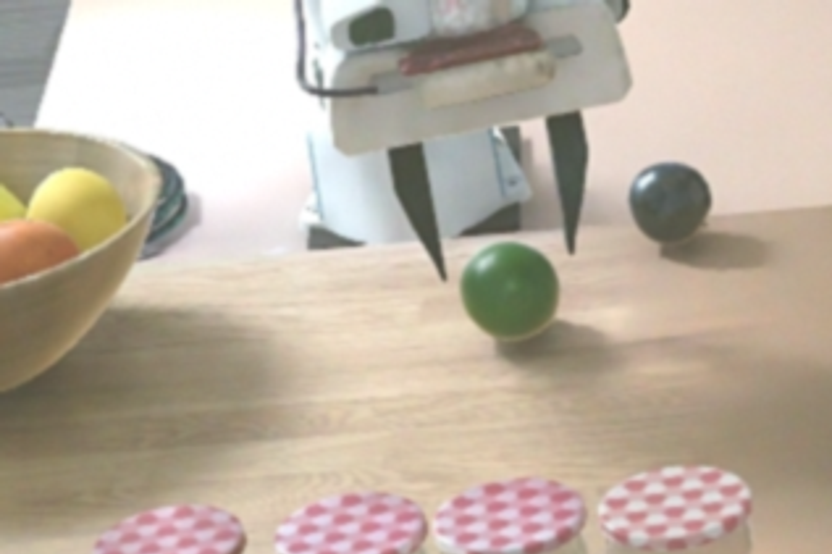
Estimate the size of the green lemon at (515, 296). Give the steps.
Actual size ≈ 6.8 cm
Edge pixels: (473, 254), (545, 326)
Size in the image = sqrt((545 - 473)^2 + (326 - 254)^2) = 102 px
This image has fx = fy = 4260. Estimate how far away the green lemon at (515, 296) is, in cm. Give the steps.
Depth = focal length * actual size / size in the image = 4260 * 6.8 / 102 = 284.0 cm
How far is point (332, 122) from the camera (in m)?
2.77
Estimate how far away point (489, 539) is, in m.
2.42
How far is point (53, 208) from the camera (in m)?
2.88
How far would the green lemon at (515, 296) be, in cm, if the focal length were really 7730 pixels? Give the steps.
Depth = focal length * actual size / size in the image = 7730 * 6.8 / 102 = 515.3 cm
